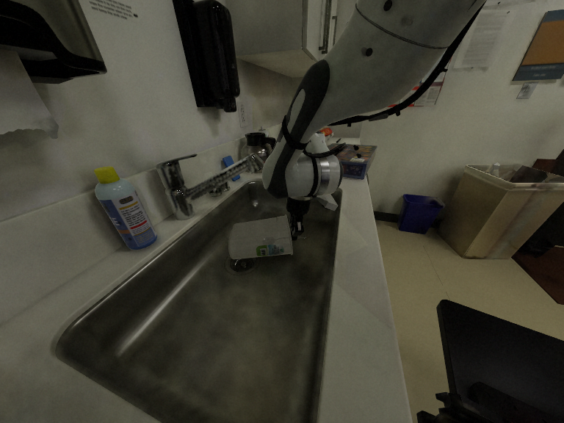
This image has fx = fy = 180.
Operator: How far does the sink faucet spout at x=237, y=167 lie from the point of view of this shot? No need to be exact.
Robot: 50 centimeters
Operator: Is the bottle at x=116, y=194 less than 23 centimeters away from where the picture was taken? Yes or no?
Robot: no
Operator: Assess if the translucent plastic container at x=258, y=241 is at a larger distance from the camera than pixel x=412, y=138. Yes or no?
Robot: no
Operator: What distance separates pixel x=397, y=349 from the camera? No need to be exact.
Robot: 26 centimeters
Operator: Tell which is farther away: pixel x=518, y=283 or pixel x=88, y=106.
Robot: pixel x=518, y=283
